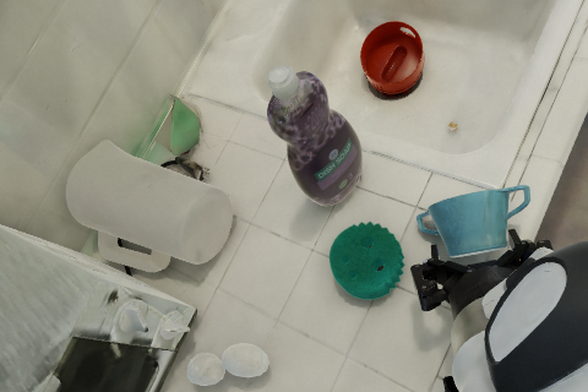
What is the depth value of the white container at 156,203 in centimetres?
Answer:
Roughly 58.0 cm.
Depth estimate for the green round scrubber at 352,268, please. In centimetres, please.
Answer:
Roughly 56.6 cm.
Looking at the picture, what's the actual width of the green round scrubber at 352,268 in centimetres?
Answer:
Roughly 9.5 cm.
